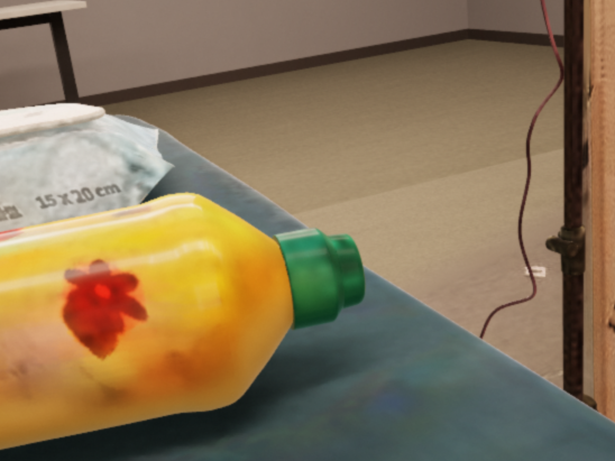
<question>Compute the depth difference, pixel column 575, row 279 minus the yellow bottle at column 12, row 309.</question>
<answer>780 mm</answer>
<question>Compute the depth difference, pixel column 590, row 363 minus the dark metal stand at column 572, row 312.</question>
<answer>355 mm</answer>
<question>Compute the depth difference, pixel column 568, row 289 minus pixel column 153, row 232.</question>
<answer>775 mm</answer>
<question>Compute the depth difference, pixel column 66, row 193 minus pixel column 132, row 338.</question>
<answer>214 mm</answer>
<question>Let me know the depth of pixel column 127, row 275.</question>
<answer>212 mm</answer>
